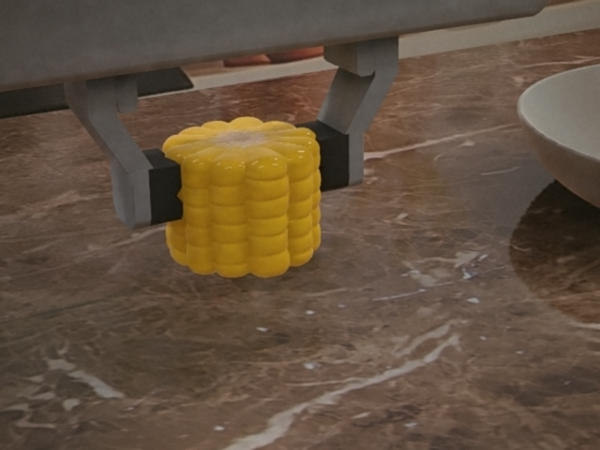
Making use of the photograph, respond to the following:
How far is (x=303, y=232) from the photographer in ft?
1.207

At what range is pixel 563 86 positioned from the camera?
27.32 inches

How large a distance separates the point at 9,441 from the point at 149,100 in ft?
1.358

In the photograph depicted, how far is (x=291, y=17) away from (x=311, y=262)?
0.696 feet

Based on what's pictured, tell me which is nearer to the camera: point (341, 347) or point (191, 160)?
point (191, 160)

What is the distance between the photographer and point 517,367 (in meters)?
0.455

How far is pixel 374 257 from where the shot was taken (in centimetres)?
55.3

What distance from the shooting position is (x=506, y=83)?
834mm

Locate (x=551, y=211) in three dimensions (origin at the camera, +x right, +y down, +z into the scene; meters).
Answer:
(0.117, -0.006, 0.607)

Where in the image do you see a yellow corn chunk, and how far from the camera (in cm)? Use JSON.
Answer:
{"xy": [236, 199], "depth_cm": 35.6}

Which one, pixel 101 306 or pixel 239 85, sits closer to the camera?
pixel 101 306

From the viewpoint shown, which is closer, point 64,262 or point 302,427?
point 302,427

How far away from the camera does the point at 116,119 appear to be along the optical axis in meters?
0.344

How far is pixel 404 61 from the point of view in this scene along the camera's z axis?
894 mm

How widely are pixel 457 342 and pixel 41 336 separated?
0.152 metres

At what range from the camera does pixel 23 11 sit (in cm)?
31.6

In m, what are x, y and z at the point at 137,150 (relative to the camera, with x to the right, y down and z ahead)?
(-0.044, -0.020, 0.350)

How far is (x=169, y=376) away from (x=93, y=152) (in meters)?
0.271
